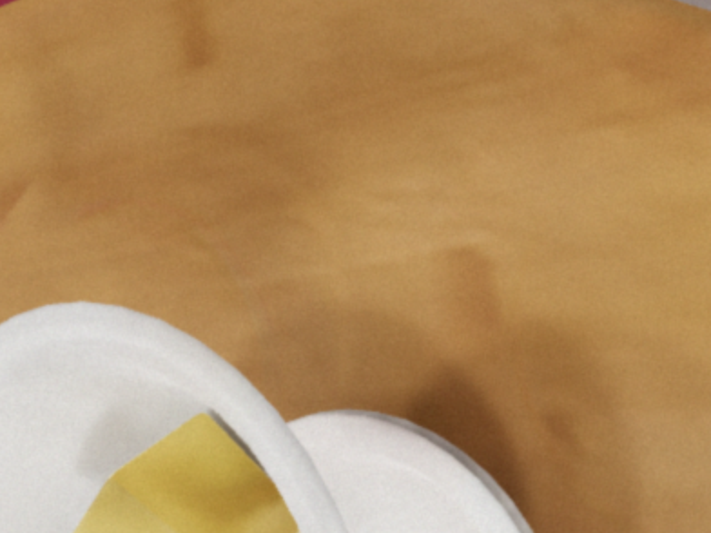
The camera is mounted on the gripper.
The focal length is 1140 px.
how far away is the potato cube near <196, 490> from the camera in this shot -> About 0.175 metres.
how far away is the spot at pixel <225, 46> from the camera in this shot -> About 0.320 metres.
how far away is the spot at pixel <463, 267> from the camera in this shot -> About 0.289 metres.
